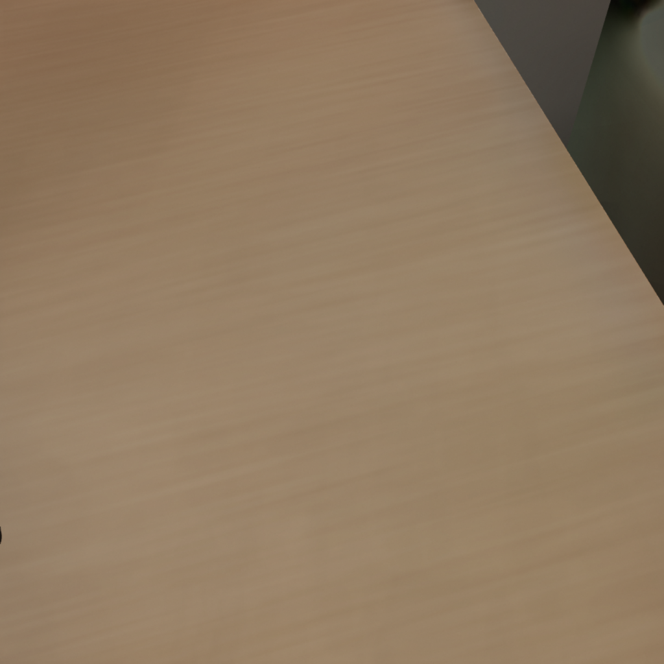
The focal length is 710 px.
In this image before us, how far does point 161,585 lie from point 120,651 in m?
0.03

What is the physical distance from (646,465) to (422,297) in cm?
14.6

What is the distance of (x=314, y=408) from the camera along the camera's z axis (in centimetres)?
37.5

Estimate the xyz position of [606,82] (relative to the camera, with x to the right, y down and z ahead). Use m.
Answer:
(0.419, -0.380, 1.082)

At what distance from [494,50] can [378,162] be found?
13.7 centimetres

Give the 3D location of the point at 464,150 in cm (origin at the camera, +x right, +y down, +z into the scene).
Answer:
(8.7, -11.9, 46.3)

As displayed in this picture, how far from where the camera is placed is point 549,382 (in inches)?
14.74

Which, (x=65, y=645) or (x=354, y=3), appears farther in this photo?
(x=354, y=3)

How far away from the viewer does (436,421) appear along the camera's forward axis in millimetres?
367

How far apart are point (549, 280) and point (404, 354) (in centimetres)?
9.7

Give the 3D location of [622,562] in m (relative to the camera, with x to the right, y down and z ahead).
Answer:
(0.133, 0.106, 0.326)

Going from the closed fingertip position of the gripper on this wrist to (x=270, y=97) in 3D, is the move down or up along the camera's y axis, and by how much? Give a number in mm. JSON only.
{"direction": "up", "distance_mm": 178}

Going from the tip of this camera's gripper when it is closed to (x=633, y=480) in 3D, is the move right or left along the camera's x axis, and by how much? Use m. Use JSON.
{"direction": "right", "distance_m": 0.144}

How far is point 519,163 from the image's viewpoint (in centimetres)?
45.5

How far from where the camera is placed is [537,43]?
5.337 feet

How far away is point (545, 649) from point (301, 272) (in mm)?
234

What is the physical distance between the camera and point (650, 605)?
0.32m

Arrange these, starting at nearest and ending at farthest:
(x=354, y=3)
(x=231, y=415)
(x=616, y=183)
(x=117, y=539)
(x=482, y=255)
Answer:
1. (x=117, y=539)
2. (x=231, y=415)
3. (x=482, y=255)
4. (x=354, y=3)
5. (x=616, y=183)

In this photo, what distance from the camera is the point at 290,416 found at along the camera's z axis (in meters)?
0.37

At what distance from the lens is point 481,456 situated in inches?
14.01

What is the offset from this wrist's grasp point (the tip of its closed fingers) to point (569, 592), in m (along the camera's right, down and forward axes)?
(0.104, 0.105, 0.245)

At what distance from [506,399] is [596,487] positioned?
0.200 ft

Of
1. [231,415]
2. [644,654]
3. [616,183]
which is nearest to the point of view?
[644,654]

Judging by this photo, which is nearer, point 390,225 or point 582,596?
point 582,596

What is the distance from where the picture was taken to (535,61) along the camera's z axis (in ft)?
5.24

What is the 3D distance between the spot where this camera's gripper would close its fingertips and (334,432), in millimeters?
294

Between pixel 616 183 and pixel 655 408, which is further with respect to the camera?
pixel 616 183
